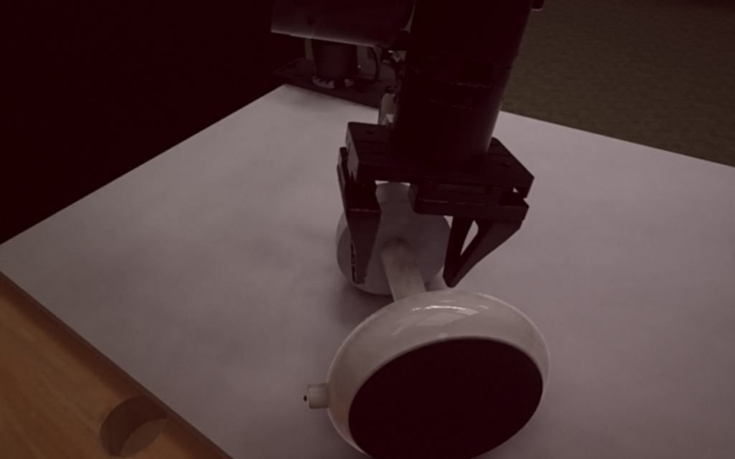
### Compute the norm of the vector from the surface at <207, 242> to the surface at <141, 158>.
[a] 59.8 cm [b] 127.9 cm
[b] 127.9 cm

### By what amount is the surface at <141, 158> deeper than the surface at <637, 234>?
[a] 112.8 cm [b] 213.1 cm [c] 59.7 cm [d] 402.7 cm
[a] 112.8 cm

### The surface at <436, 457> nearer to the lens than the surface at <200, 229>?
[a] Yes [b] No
[a] Yes

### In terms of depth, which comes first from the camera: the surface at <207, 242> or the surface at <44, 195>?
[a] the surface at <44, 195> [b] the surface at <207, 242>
[b] the surface at <207, 242>

